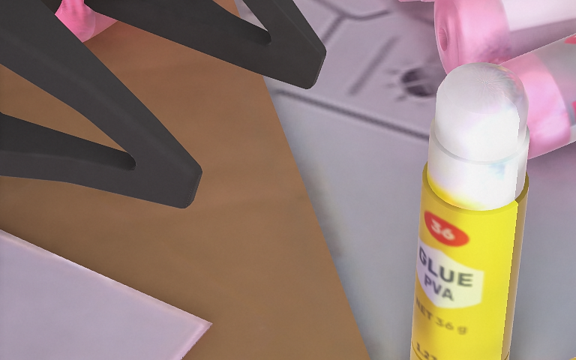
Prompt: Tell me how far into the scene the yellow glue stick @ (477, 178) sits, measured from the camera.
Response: 453mm from the camera.

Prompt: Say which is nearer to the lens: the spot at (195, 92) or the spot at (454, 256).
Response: That's the spot at (454, 256).

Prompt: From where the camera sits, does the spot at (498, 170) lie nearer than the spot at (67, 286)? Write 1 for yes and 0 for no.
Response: 1

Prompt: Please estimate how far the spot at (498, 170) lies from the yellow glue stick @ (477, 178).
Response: Somewhere around 5mm.

